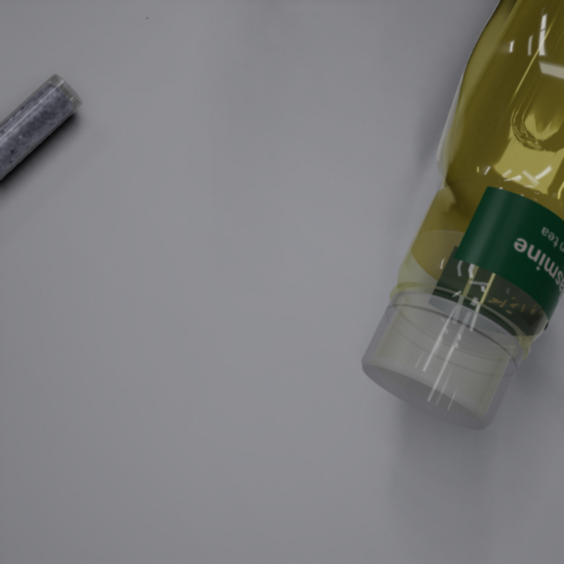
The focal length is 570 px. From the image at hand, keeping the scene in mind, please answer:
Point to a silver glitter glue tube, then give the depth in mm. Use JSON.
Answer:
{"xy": [29, 133], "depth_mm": 219}

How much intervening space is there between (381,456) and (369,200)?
0.089 meters

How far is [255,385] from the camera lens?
19.2 centimetres

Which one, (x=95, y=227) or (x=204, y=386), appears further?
(x=95, y=227)

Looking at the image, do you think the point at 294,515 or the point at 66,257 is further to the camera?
the point at 66,257

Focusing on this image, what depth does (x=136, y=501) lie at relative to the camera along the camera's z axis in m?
0.184

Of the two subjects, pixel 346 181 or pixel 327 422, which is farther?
pixel 346 181

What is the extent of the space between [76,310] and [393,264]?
4.51 inches

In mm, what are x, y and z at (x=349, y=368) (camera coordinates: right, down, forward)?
(22, 29, 191)

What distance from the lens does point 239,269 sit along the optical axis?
20.6cm

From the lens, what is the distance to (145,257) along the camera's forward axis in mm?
211

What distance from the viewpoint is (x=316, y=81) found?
0.227m

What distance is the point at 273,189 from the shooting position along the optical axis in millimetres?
214

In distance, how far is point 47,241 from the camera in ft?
0.712

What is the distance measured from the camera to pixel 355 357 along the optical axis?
192mm

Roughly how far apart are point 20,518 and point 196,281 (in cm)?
9.6

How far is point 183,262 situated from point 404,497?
4.27 inches

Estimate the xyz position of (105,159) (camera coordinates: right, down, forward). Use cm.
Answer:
(-6.9, -4.8, 22.6)
